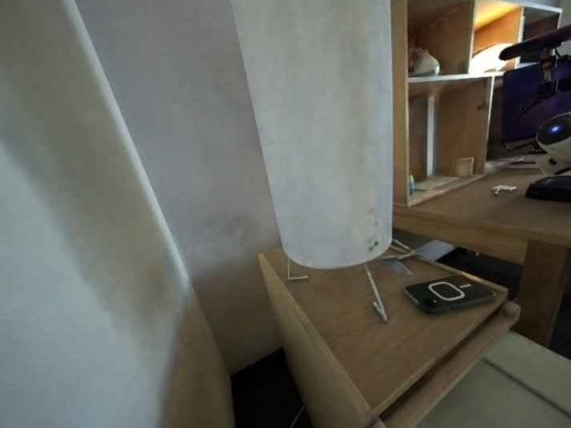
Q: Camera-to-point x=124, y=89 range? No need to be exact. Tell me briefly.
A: I'd estimate 58 cm.
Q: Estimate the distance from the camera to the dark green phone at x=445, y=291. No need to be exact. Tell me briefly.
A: Depth: 38 cm.
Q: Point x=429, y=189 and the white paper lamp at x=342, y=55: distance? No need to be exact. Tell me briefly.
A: roughly 87 cm
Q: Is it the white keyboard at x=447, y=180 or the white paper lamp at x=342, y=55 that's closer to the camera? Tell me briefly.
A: The nearer one is the white paper lamp.
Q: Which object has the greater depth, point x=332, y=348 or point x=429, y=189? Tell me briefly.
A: Point x=429, y=189 is further away.
